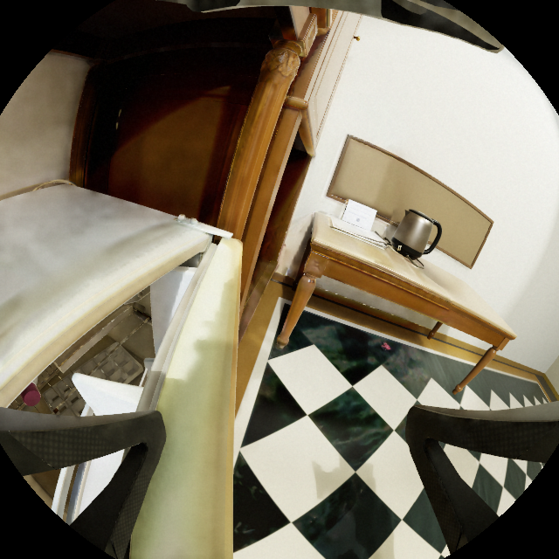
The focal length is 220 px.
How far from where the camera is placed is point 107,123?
1.060 ft

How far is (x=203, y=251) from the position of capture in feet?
0.95

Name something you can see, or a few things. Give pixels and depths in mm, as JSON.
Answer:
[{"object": "steel kettle", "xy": [417, 227], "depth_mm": 751}, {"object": "white card", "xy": [350, 214], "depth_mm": 944}]

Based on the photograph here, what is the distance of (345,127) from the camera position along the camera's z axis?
0.83 m

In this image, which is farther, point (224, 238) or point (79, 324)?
point (224, 238)

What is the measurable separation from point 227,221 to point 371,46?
1.20 metres

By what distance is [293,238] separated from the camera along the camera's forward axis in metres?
1.11

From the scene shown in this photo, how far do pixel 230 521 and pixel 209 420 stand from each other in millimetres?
52

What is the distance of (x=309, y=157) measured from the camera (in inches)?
35.40

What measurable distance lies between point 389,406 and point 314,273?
0.57m

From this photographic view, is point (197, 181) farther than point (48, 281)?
Yes

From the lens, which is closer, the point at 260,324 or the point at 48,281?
the point at 48,281

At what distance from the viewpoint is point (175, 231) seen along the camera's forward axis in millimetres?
251

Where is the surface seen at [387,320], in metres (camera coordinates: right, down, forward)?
(0.636, 0.245, 1.197)

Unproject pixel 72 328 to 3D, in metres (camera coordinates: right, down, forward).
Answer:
(-0.142, 0.034, 0.104)

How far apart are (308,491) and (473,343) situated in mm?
1599

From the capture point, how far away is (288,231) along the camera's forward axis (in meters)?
1.09

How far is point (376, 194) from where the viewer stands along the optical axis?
929 mm
